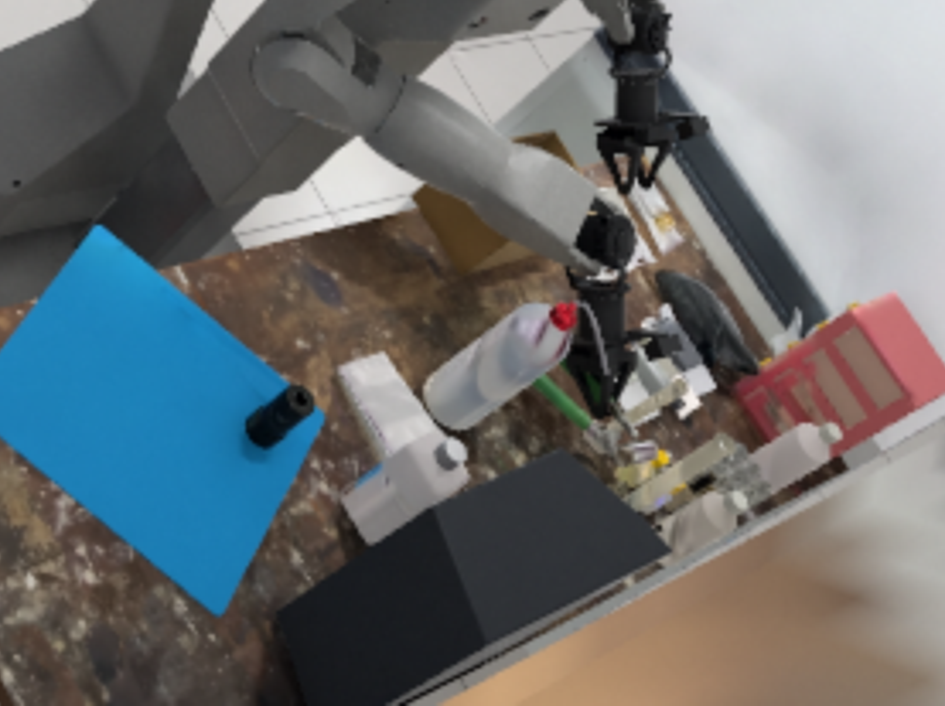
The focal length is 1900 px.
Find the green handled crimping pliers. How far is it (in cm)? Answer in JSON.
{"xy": [540, 383], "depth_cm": 231.5}
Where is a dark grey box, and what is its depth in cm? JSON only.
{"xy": [595, 540], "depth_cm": 192.1}
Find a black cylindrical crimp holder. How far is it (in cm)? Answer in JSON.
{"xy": [271, 421], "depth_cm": 208.8}
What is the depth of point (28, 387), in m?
1.987
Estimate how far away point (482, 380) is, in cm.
223.1
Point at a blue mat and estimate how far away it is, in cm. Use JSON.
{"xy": [93, 353], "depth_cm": 206.1}
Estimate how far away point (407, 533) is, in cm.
184.7
